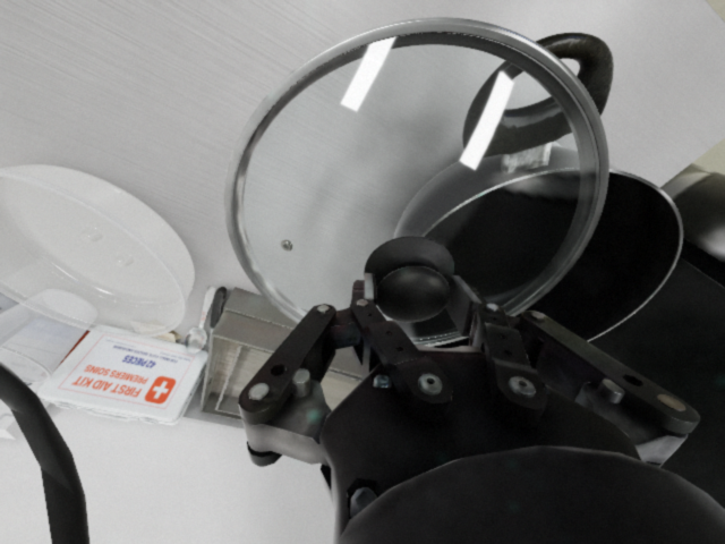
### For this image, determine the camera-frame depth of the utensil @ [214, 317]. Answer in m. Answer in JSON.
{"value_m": 0.435}

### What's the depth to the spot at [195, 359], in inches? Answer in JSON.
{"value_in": 19.6}

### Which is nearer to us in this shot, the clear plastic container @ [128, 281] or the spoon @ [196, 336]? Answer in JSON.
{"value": "clear plastic container"}

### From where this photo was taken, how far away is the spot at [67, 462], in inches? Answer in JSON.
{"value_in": 2.4}

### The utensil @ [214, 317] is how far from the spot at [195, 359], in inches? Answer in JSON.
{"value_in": 5.3}

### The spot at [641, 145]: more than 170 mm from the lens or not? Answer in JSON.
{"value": true}

